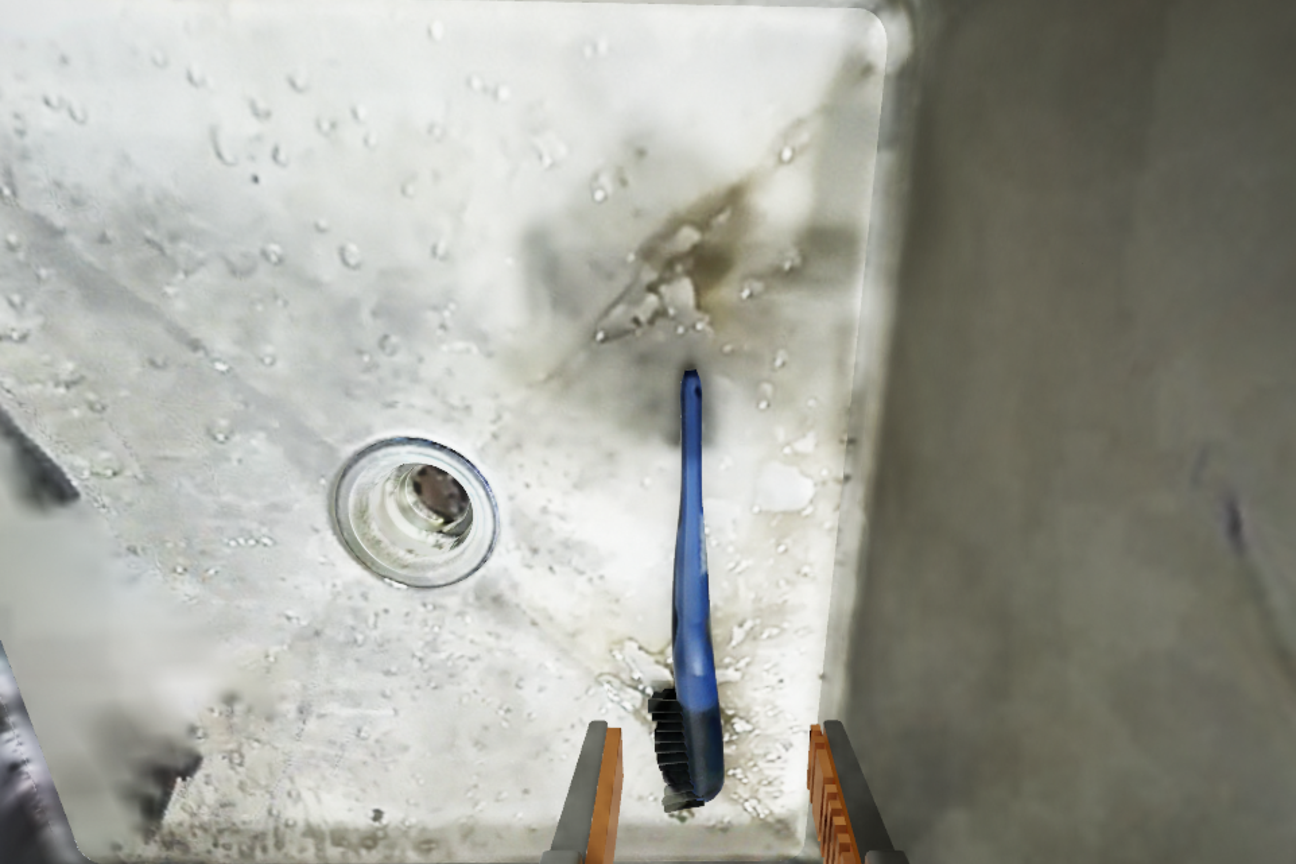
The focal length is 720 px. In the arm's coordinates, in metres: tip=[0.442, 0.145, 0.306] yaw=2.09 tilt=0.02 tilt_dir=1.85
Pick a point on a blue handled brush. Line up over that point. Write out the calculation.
Blue handled brush: pixel (678, 711)
Spot straight below the gripper: (690, 454)
Gap right in the image: about -0.007 m
Gap up in the image: about -0.149 m
Image right, in the arm's axes = (cos(yaw), sin(yaw)) = (cos(2.09), sin(2.09)) = (-0.496, 0.868)
Image up, in the arm's axes = (-sin(yaw), cos(yaw)) = (-0.868, -0.496)
Move = gap right * image right + gap up * image up = -0.007 * (-0.496, 0.868) + (-0.149) * (-0.868, -0.496) = (0.133, 0.068) m
Target = tip + move = (0.442, 0.145) + (0.133, 0.068) = (0.575, 0.213) m
Length of the move = sqrt(0.133^2 + 0.068^2) = 0.149 m
Already lined up (within 0.02 m)? 0.149 >= 0.02, so no
